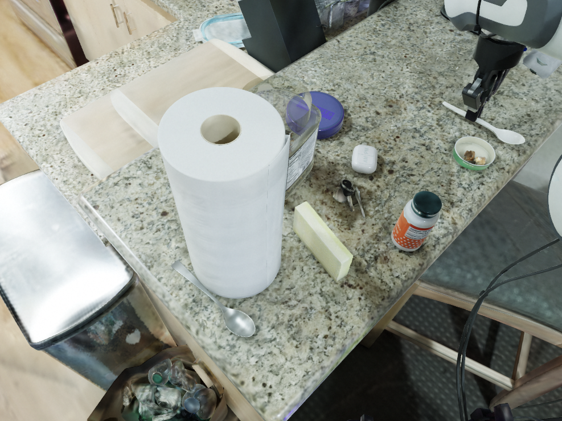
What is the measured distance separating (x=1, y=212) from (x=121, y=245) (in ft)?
2.01

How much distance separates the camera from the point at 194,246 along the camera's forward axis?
1.690 feet

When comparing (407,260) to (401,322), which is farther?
(401,322)

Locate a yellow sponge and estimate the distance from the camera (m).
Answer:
(306, 221), 0.615 m

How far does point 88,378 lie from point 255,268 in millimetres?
863

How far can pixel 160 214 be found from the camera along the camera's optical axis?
689 millimetres

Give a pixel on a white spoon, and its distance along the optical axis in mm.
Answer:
(512, 137), 804 mm

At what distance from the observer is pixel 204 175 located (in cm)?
38.4

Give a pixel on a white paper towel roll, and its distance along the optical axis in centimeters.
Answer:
[216,156], 39.8 centimeters

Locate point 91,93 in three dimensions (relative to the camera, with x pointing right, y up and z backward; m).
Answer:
(-0.466, 0.288, -1.011)

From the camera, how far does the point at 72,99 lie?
3.268 ft

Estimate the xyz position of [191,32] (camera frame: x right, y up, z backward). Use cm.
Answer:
(-25.3, 50.2, -116.8)

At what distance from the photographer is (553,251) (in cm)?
105.6

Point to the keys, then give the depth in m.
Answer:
(343, 194), 0.724 m

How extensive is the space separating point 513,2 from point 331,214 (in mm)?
381

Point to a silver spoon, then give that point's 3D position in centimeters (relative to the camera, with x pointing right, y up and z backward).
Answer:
(236,321), at (-6.5, -16.0, -59.0)

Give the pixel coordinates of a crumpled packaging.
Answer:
[169, 401]

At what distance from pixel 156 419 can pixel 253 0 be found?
1064 mm

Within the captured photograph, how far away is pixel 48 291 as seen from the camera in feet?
3.07

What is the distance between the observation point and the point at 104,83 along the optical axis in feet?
3.39

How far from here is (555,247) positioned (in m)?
1.06

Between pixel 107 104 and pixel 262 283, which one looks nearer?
pixel 262 283

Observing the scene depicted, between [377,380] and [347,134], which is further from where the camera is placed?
[377,380]
